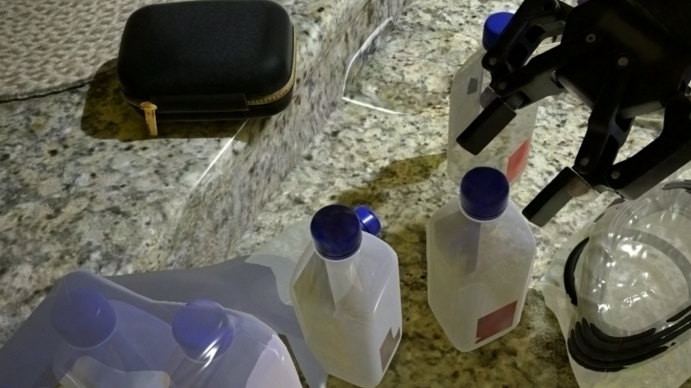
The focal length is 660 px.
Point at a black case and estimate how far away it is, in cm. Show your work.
Location: (178, 59)
Opposite edges: (116, 75), (296, 46)
Size in the image = √((296 - 116)² + (75 - 46)²) = 182 px
Physical size ≈ 13.9 cm
Distance from the camera = focal length · physical size / size in the image = 660 · 13.9 / 182 = 50.4 cm
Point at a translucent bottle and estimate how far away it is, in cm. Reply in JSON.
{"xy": [472, 269], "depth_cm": 42.6}
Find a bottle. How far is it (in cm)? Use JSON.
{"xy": [361, 348], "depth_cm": 45.1}
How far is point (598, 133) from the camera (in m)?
0.356
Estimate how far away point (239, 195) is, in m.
0.581
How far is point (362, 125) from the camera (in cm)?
68.8
